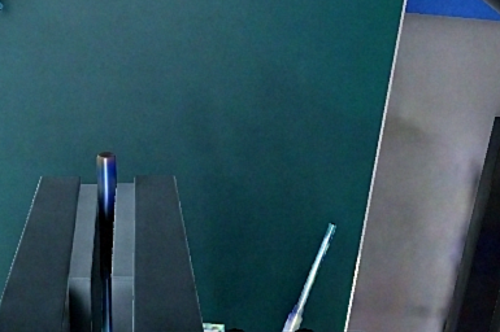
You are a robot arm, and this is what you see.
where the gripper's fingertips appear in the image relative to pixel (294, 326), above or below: above
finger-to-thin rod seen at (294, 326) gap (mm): 179
